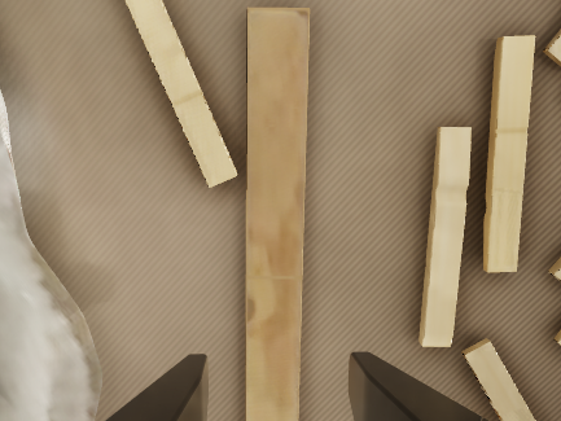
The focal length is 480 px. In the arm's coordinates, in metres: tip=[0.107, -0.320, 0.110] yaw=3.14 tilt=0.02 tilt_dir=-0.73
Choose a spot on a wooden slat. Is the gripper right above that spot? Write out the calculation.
Wooden slat: at (270, 403)
Going straight down, the gripper lands at: (269, 287)
Gap right in the image: about 0.000 m
Gap up in the image: about -0.043 m
Image right, in the arm's axes = (cos(yaw), sin(yaw)) = (cos(3.14), sin(3.14)) = (-1.000, 0.002)
Image up, in the arm's axes = (-sin(yaw), cos(yaw)) = (-0.002, -1.000)
Move = gap right * image right + gap up * image up = 0.000 * (-1.000, 0.002) + (-0.043) * (-0.002, -1.000) = (0.000, 0.043) m
Goal = tip + move = (0.107, -0.320) + (0.000, 0.043) = (0.107, -0.277) m
Distance to move = sqrt(0.000^2 + 0.043^2) = 0.043 m
Lined up (within 0.02 m)? 0.043 >= 0.02, so no
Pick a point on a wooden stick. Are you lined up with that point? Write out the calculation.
Wooden stick: at (202, 119)
Going straight down, the gripper lands at: (269, 287)
Gap right in the image: about -0.021 m
Gap up in the image: about 0.055 m
Image right, in the arm's axes = (cos(yaw), sin(yaw)) = (cos(3.14), sin(3.14)) = (-1.000, 0.002)
Image up, in the arm's axes = (-sin(yaw), cos(yaw)) = (-0.002, -1.000)
Move = gap right * image right + gap up * image up = -0.021 * (-1.000, 0.002) + 0.055 * (-0.002, -1.000) = (0.021, -0.055) m
Goal = tip + move = (0.107, -0.320) + (0.021, -0.055) = (0.128, -0.375) m
Distance to move = sqrt(0.021^2 + (-0.055)^2) = 0.059 m
Lined up (within 0.02 m)? 0.059 >= 0.02, so no
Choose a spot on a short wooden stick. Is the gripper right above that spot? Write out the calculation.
Short wooden stick: at (509, 147)
Going straight down, the gripper lands at: (269, 287)
Gap right in the image: about 0.075 m
Gap up in the image: about 0.047 m
Image right, in the arm's axes = (cos(yaw), sin(yaw)) = (cos(3.14), sin(3.14)) = (-1.000, 0.002)
Image up, in the arm's axes = (-sin(yaw), cos(yaw)) = (-0.002, -1.000)
Move = gap right * image right + gap up * image up = 0.075 * (-1.000, 0.002) + 0.047 * (-0.002, -1.000) = (-0.075, -0.047) m
Goal = tip + move = (0.107, -0.320) + (-0.075, -0.047) = (0.032, -0.367) m
Distance to move = sqrt((-0.075)^2 + (-0.047)^2) = 0.089 m
Lined up (within 0.02 m)? 0.089 >= 0.02, so no
